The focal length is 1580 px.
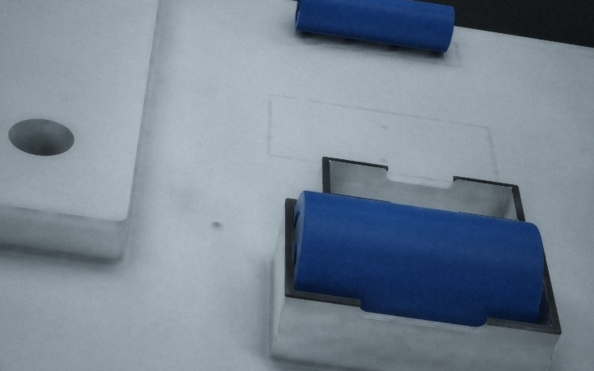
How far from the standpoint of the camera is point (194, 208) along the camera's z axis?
41.9 centimetres

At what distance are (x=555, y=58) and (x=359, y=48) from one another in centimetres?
6.8

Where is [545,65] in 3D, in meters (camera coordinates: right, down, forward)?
(0.081, -0.039, 0.517)

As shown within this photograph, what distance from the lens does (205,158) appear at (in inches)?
17.26

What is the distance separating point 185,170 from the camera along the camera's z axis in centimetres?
43.2

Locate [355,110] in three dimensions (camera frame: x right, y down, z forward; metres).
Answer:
(0.018, -0.023, 0.474)

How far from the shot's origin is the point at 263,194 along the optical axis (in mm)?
429

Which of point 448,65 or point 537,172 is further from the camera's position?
point 448,65

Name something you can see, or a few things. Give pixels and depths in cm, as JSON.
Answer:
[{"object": "large blue cylinder", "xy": [397, 250], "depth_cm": 36.8}, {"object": "blue rod", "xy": [430, 18], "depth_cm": 50.2}]

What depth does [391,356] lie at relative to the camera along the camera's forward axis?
1.226ft

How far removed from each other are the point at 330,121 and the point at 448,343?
0.370 ft

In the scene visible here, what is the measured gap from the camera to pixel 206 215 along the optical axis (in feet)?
1.368

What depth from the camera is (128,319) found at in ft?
1.237

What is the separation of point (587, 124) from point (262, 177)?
0.116m

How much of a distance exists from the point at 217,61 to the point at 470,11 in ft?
0.372

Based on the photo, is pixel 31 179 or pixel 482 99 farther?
pixel 482 99

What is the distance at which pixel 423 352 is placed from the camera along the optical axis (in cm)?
37.3

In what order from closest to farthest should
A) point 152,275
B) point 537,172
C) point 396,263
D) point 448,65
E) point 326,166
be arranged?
point 396,263, point 152,275, point 326,166, point 537,172, point 448,65
